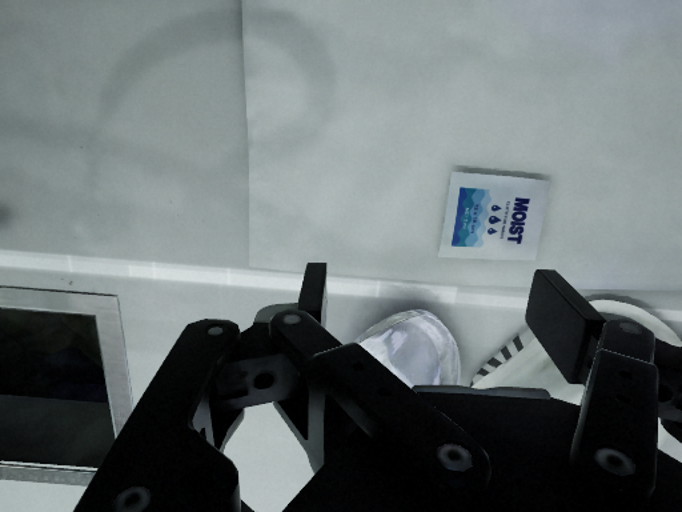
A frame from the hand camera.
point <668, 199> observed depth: 10 inches.
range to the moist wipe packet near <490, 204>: 10 inches.
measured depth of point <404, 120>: 10 inches.
